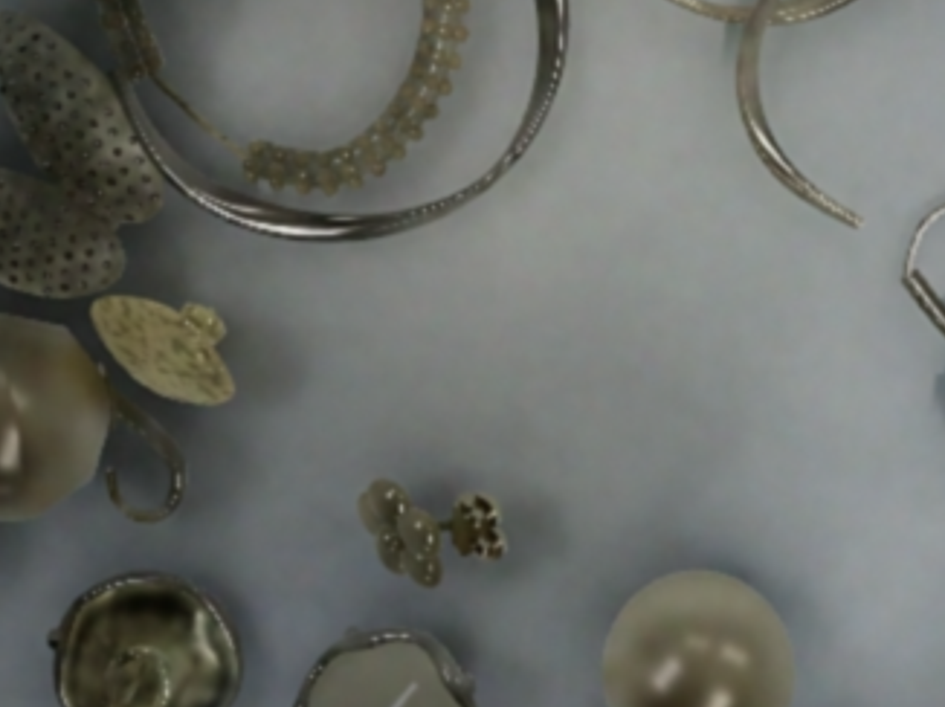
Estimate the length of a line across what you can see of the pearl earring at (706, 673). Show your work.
Actual size ≈ 1.9 cm
Edge pixels: (602, 667), (796, 679)
Size in pixels = sqrt((796 - 602)^2 + (679 - 667)^2) = 194 px
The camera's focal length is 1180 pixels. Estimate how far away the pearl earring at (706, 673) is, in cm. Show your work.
Depth = focal length * actual size / size in pixels = 1180 * 1.9 / 194 = 11.6 cm
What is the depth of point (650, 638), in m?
0.116
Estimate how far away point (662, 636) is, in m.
0.115
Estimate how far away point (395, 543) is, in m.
0.118
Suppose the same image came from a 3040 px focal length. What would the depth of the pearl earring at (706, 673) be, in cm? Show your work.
Depth = focal length * actual size / size in pixels = 3040 * 1.9 / 194 = 29.8 cm
